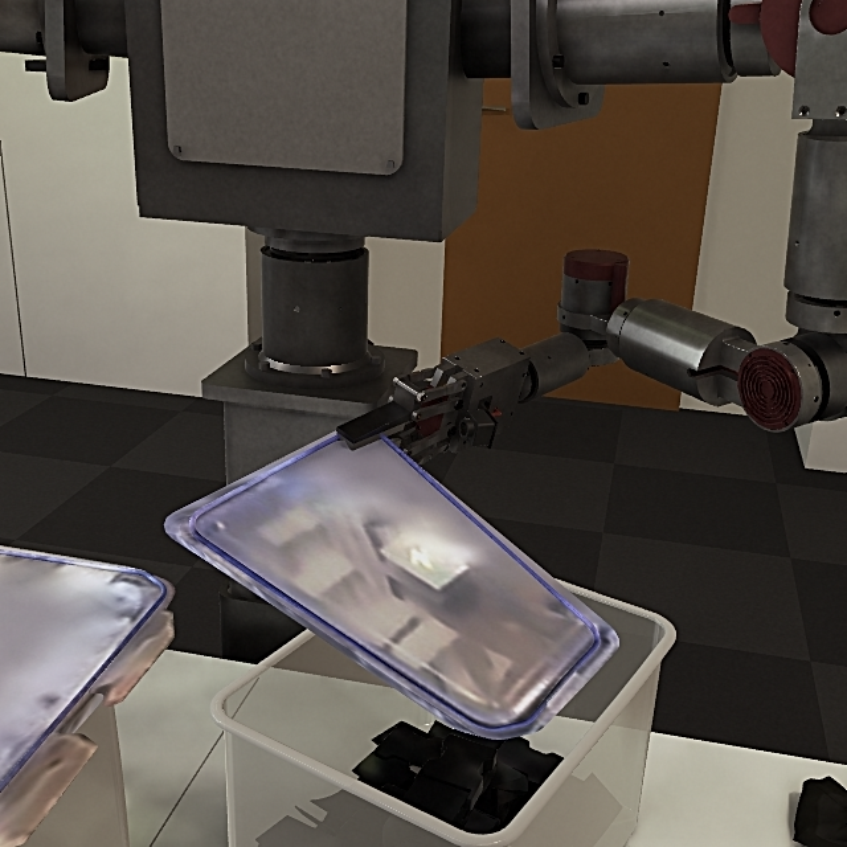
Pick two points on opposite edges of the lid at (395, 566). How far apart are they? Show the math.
Real size ≈ 28.0 cm
Edge pixels: (254, 471), (579, 690)
Apparent size = √((579 − 254)² + (690 − 471)²) = 392 px
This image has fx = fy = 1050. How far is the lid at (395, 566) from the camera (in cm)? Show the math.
Depth = focal length × real size / apparent size = 1050 × 28.0 / 392 = 75.0 cm
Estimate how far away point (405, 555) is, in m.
0.738
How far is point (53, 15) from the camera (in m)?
0.863
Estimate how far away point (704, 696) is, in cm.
223.0
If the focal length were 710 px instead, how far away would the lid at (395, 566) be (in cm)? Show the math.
Depth = focal length × real size / apparent size = 710 × 28.0 / 392 = 50.7 cm
